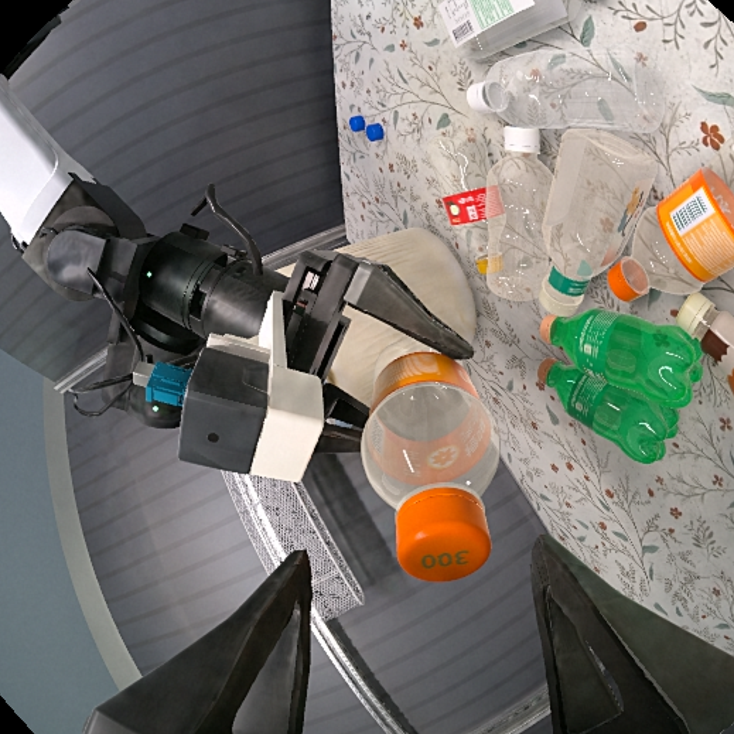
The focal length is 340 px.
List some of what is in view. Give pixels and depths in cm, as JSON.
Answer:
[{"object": "large clear plastic bottle", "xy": [542, 96], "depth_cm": 15.5}, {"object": "green plastic bottle", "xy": [651, 374], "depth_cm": 17.9}]

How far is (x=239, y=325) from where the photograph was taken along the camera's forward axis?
0.581 feet

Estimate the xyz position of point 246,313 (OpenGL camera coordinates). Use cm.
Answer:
(-6.4, 2.9, -17.5)

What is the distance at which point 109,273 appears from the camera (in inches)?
5.89

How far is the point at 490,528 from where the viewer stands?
1.909 feet

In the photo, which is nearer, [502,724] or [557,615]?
[557,615]

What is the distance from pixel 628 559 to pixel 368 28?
0.835 meters

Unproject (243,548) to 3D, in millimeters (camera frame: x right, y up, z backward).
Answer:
(-244, -345, -572)

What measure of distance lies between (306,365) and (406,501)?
0.090m

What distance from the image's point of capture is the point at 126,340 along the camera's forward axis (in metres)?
0.187

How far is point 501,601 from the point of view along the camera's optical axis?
0.515m

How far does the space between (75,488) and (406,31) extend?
1085 mm

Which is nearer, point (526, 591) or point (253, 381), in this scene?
point (253, 381)

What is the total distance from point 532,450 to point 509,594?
310 millimetres

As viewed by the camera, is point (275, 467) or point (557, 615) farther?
point (275, 467)

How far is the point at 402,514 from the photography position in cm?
10.1

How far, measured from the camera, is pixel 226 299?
176 mm

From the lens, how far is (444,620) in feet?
1.663
